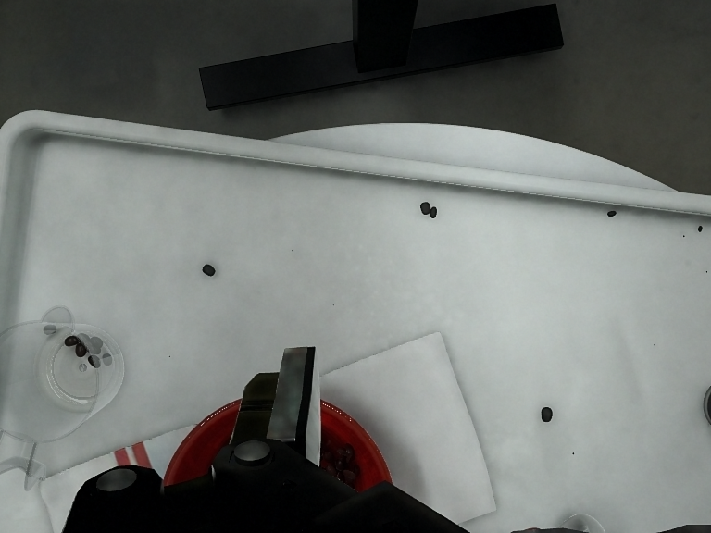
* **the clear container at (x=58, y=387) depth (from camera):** 572 mm
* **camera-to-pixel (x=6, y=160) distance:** 553 mm
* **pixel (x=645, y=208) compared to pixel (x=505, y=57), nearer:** pixel (x=645, y=208)
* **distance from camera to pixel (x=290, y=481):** 104 mm
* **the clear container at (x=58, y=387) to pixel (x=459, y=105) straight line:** 924 mm
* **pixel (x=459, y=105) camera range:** 1308 mm
